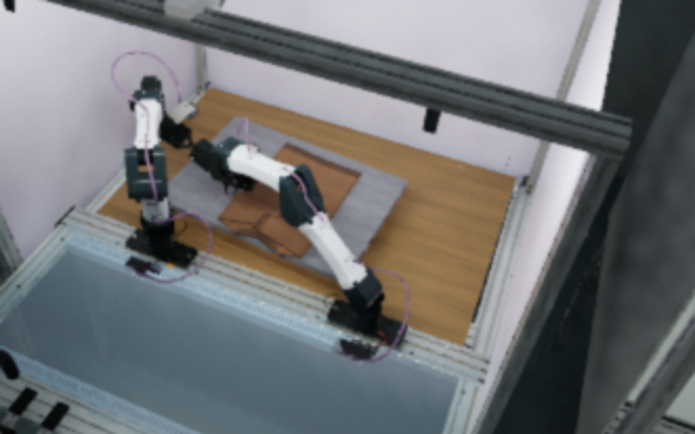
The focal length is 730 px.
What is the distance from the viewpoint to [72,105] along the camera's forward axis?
1.933m

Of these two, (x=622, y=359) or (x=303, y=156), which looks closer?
(x=622, y=359)

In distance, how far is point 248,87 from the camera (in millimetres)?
2566

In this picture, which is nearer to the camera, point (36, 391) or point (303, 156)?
point (36, 391)

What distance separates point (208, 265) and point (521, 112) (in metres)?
1.225

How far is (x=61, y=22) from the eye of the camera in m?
1.772

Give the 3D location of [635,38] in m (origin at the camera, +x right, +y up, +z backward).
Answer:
(1.212, 0.756, -3.122)

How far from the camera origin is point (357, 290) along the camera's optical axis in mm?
1780

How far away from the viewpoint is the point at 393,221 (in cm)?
218.2

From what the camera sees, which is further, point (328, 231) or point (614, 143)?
point (328, 231)

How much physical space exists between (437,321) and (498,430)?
2.777ft

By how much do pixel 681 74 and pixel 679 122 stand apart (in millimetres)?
230

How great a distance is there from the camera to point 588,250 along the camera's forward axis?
323.4 cm

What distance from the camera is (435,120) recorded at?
1061 mm

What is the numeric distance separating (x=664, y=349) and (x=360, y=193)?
89.2cm

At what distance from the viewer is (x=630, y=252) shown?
1.849 meters

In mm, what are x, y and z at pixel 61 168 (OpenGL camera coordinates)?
(-799, 134, -1986)
